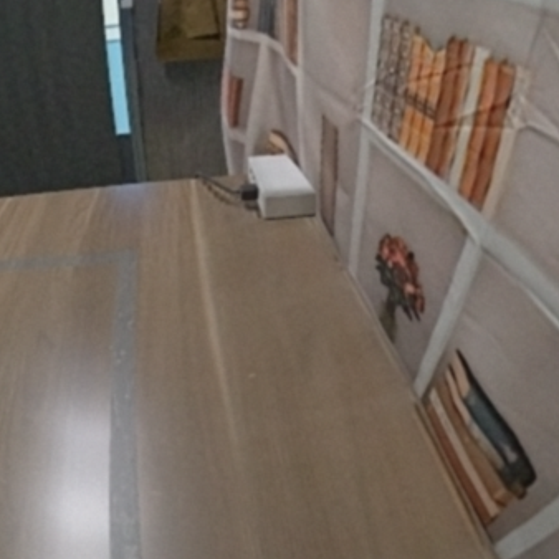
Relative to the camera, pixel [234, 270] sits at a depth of 529 mm.
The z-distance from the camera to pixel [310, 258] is 554 mm.
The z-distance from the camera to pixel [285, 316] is 469 mm.
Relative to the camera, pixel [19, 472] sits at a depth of 292 mm.
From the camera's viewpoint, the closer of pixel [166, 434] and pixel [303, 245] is pixel [166, 434].
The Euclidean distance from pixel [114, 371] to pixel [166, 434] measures 90 mm.
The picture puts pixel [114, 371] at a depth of 393 mm.
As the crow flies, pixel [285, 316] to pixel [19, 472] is 308 mm.
